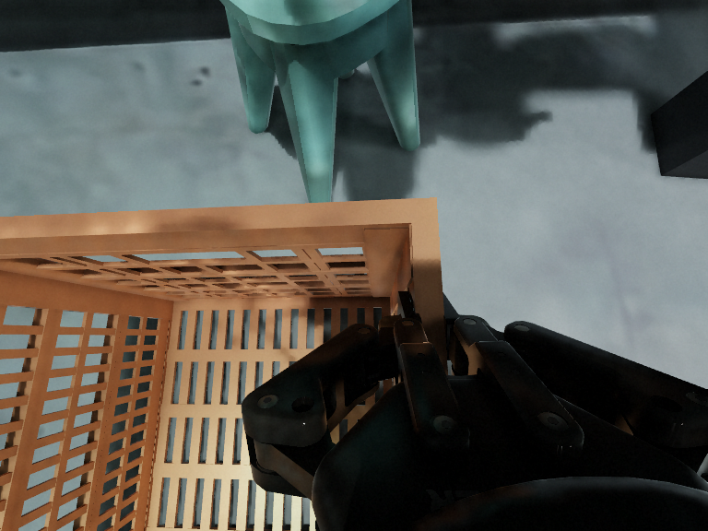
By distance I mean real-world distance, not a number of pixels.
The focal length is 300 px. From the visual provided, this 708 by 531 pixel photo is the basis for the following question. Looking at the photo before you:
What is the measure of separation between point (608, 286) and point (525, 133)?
0.27 metres

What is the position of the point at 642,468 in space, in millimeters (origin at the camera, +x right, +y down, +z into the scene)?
(61, 43, 64)

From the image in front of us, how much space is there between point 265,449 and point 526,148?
1.864ft

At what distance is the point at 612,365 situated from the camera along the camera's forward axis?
9.3cm

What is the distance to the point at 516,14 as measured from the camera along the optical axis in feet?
1.84

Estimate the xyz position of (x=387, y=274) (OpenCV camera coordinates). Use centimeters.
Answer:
(3.0, 0.8, 26.5)

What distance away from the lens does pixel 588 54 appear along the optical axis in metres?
0.54

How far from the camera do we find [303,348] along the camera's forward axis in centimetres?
40.6

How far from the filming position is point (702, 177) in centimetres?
47.1

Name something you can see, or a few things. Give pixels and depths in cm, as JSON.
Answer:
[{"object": "orange crate", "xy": [48, 245], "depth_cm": 18.1}]

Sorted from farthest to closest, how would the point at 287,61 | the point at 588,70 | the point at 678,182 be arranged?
the point at 588,70 → the point at 678,182 → the point at 287,61

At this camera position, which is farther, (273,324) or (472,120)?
(472,120)

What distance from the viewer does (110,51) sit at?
0.56 m

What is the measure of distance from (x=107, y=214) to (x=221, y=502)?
38.2 cm

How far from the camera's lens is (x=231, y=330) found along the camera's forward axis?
1.420 ft

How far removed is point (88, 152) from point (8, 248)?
0.44 m

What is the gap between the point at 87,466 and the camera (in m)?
0.30
